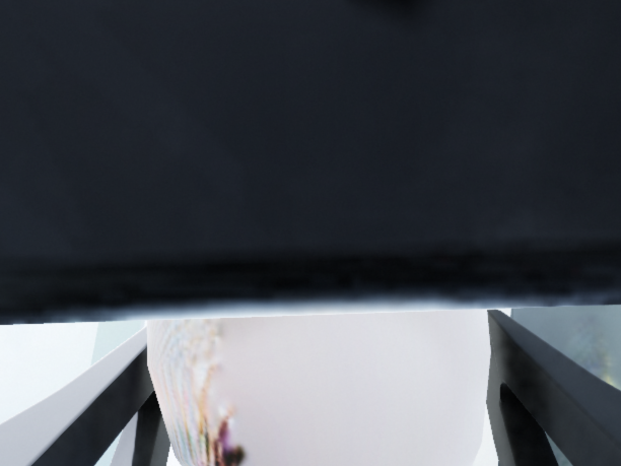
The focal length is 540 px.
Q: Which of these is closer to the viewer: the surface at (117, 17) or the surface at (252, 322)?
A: the surface at (117, 17)
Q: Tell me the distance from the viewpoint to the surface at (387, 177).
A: approximately 1.8 centimeters
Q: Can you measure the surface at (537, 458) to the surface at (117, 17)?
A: approximately 10.3 centimeters
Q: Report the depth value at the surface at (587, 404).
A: approximately 7.2 centimeters
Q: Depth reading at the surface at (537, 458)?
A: approximately 9.6 centimeters
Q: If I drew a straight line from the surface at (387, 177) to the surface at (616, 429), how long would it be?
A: approximately 6.4 centimeters
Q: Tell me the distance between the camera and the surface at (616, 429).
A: approximately 6.6 centimeters
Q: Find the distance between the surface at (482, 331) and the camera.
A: approximately 9.2 centimeters
